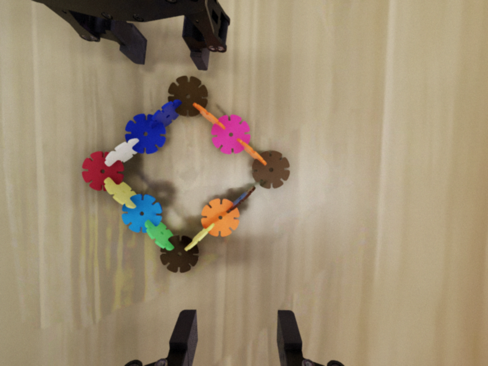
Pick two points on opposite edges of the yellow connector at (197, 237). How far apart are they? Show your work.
Real span ≈ 3.1 cm
Edge pixels: (185, 250), (213, 222)
Span in the image = sqrt((213 - 185)^2 + (250 - 222)^2) = 40 px
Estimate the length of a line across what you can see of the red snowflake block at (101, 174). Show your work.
Real span ≈ 2.6 cm
Edge pixels: (101, 189), (103, 157)
Span in the image = sqrt((103 - 101)^2 + (189 - 157)^2) = 32 px
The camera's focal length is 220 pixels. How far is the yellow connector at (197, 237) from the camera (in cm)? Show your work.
Depth = focal length * real span / span in the image = 220 * 3.1 / 40 = 17.1 cm
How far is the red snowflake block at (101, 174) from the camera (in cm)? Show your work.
Depth = focal length * real span / span in the image = 220 * 2.6 / 32 = 17.9 cm
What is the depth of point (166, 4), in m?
0.093
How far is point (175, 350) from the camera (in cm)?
9.0
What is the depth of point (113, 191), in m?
0.165
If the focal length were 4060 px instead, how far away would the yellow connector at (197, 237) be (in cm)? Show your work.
Depth = focal length * real span / span in the image = 4060 * 3.1 / 40 = 314.6 cm
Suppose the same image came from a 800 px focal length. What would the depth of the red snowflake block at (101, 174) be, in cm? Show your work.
Depth = focal length * real span / span in the image = 800 * 2.6 / 32 = 65.0 cm
